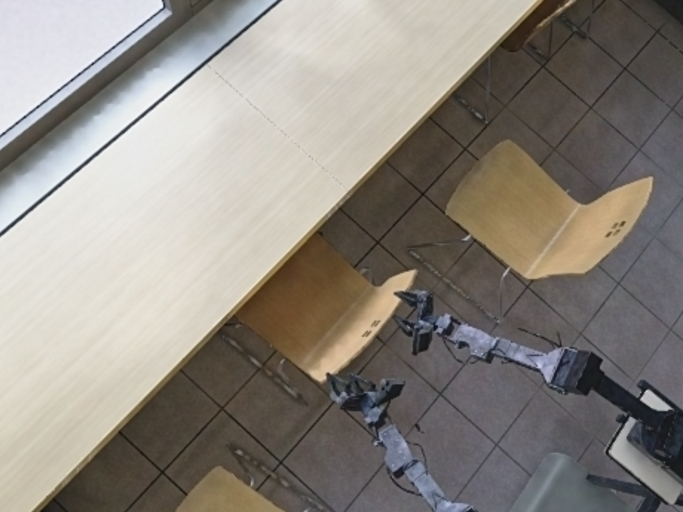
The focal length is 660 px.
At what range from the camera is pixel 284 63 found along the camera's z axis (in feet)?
6.855

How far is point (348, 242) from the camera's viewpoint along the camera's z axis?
8.955ft

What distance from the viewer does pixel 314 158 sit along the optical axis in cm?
201.8

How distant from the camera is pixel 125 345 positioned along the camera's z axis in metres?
1.827

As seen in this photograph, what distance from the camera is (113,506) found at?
7.872ft

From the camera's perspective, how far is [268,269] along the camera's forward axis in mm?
1917

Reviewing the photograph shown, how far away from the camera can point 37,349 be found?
1.804 m

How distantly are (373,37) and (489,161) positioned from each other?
62.6 cm

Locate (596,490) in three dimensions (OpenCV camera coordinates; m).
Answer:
(0.940, 0.866, 2.361)

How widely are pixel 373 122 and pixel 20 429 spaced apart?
1303 mm

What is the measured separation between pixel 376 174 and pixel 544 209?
76.2 cm

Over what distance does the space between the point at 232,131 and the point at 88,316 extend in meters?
0.671

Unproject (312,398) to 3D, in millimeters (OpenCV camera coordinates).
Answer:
(-109, 551, 2557)

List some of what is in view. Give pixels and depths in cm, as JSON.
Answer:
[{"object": "wooden chair", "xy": [514, 226], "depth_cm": 234.9}]

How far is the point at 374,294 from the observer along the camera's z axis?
85.63 inches

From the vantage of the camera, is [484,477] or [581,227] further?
[484,477]

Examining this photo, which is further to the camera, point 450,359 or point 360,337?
point 450,359

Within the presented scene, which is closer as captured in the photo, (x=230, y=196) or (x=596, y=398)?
(x=230, y=196)
